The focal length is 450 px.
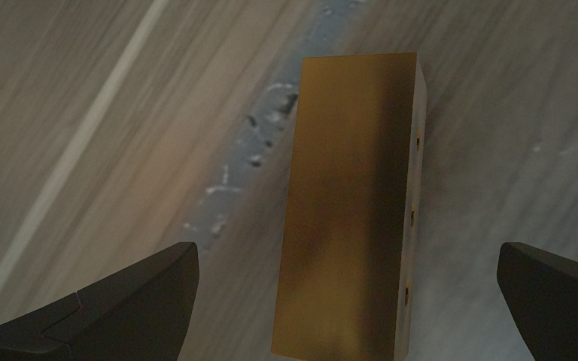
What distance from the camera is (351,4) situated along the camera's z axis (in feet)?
0.660

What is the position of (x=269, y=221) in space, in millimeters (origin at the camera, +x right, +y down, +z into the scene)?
(-9, 18, 201)

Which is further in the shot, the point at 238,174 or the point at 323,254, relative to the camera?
the point at 238,174

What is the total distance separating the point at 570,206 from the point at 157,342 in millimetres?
145

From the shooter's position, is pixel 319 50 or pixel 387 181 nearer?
pixel 387 181

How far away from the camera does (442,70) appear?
181 millimetres

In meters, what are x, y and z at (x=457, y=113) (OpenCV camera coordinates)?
(0.066, -0.026, 0.177)

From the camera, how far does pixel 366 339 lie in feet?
0.453

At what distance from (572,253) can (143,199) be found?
0.189m

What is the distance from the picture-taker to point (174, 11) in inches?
9.48

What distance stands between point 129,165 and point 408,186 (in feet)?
0.505

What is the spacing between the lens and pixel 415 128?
0.498ft

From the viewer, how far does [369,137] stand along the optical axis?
147 mm

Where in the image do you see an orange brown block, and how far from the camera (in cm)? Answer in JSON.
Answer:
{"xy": [353, 318], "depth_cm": 14.1}

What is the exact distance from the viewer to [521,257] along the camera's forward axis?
9.7cm

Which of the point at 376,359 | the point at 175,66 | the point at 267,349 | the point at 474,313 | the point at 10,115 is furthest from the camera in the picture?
the point at 10,115

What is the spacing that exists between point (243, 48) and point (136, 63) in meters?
0.066

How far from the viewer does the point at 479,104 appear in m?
0.174
